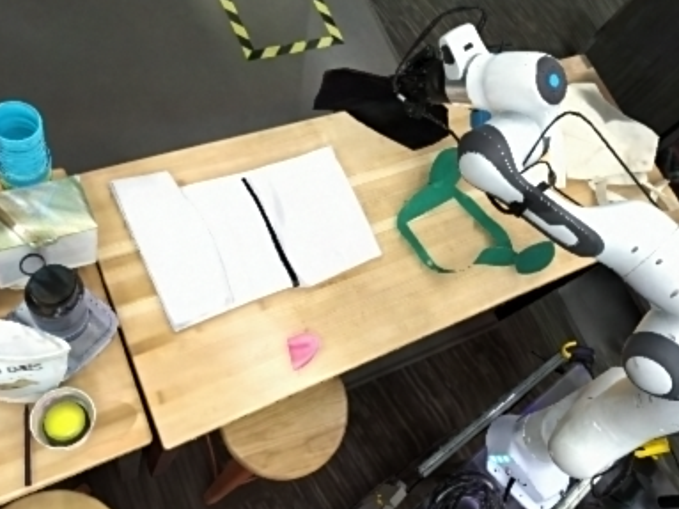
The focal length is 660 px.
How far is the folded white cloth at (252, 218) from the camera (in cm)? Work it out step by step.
Physical size ≈ 50.0 cm
Edge pixels: (142, 256), (350, 186)
Size in pixels = √((350 − 142)² + (256 − 186)²) = 219 px
Depth = focal length × physical size / size in pixels = 660 × 50.0 / 219 = 150.7 cm
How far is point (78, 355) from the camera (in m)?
1.18
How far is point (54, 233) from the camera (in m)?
1.11
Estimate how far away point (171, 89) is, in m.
2.72
